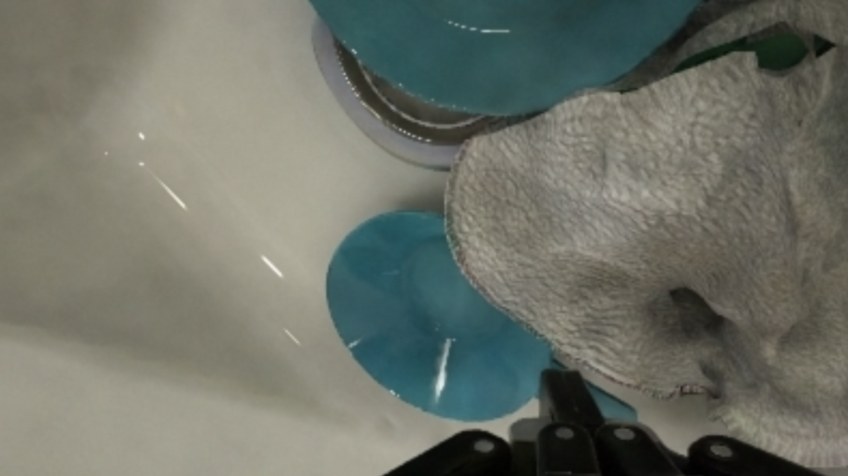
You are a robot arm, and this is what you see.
### What left-right and up-down translation of the end effector aligns it with pixel column 836, row 269, leaving depth alone (millimetres)? Answer in a sentence.
That's 83 mm right and 40 mm up.

### In the wrist-mounted camera's picture, how far above or below the tool's aim does pixel column 7, row 251 appear (millimetres)? Tell me briefly.
33 mm up relative to the gripper axis.

### what's the forward distance to pixel column 7, row 251 from the fingertips along the approach axis
Use millimetres. Answer in a sentence.
It's 64 mm.

### Tell me the along-axis distance from the gripper's tips to pixel column 836, row 269. Use millimetres. Tell me briefly.
Estimated 5 mm.

